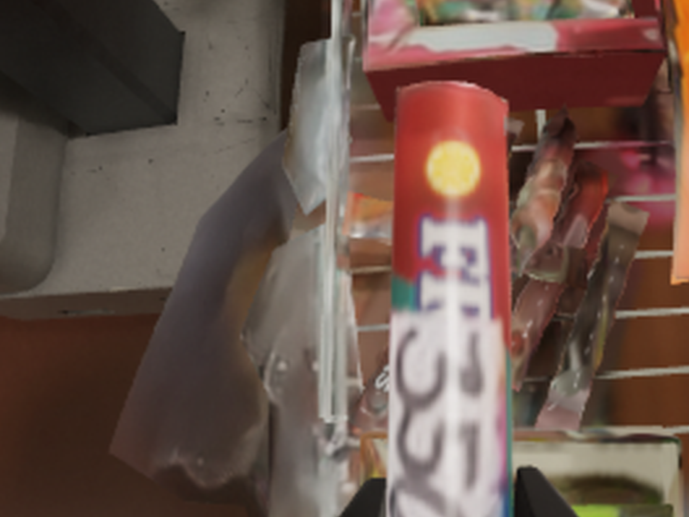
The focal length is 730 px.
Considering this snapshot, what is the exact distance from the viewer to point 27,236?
2.503 feet

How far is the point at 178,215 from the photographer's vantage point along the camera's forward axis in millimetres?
795

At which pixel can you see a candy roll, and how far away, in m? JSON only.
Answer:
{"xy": [442, 275], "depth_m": 0.109}

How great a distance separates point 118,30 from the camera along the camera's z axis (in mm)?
680

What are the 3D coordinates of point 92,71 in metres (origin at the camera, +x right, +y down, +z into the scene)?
(-0.249, -0.184, 0.681)

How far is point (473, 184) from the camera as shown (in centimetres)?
11.3

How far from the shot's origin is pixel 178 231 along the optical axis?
31.16 inches

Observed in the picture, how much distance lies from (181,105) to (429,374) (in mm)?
774

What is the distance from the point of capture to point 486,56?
10.85 inches

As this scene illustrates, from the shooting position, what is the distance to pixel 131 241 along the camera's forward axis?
2.628 ft

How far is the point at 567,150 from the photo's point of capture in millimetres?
296

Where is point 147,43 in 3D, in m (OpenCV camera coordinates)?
(-0.212, -0.230, 0.745)
